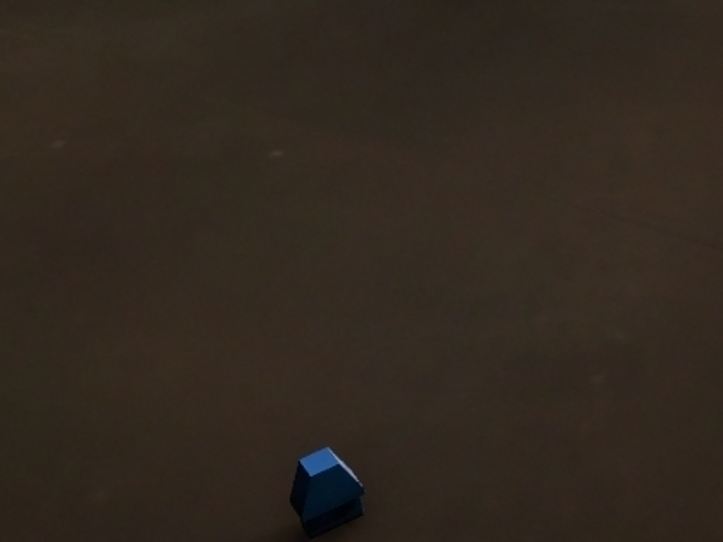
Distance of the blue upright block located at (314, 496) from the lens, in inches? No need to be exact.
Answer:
39 inches.
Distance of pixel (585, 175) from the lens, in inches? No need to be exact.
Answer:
44 inches.
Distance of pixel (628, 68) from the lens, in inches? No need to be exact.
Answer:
46 inches.
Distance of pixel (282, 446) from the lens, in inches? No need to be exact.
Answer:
41 inches.
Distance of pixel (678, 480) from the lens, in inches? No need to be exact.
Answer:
39 inches.
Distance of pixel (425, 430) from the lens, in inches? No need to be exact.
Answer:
41 inches.
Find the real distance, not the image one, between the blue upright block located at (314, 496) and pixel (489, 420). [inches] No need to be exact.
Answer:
About 3 inches.
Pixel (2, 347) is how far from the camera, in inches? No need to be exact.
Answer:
Around 43 inches.
